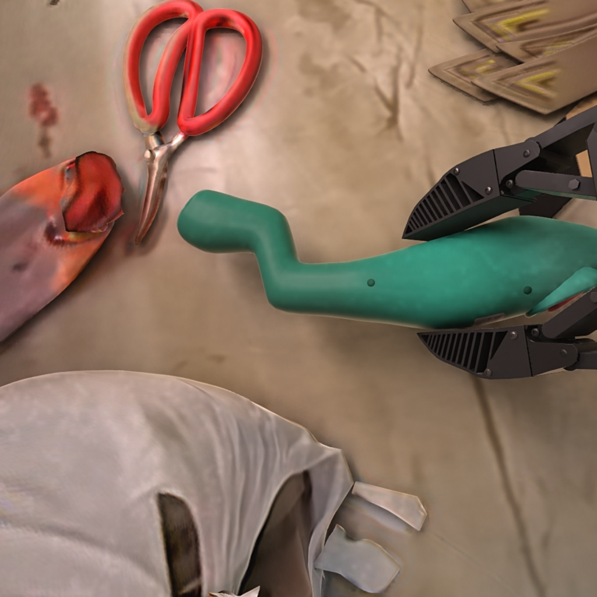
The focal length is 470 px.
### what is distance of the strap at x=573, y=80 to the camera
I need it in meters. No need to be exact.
0.28 m

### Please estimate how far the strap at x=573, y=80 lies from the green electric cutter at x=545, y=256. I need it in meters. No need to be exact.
0.13 m

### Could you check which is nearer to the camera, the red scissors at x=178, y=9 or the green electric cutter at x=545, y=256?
The green electric cutter

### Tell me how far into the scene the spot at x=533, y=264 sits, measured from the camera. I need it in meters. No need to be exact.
0.23 m

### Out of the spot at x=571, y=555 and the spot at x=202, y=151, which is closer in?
The spot at x=571, y=555

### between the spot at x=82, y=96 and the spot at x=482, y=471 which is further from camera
The spot at x=82, y=96

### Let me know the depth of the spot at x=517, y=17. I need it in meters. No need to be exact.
0.29 m

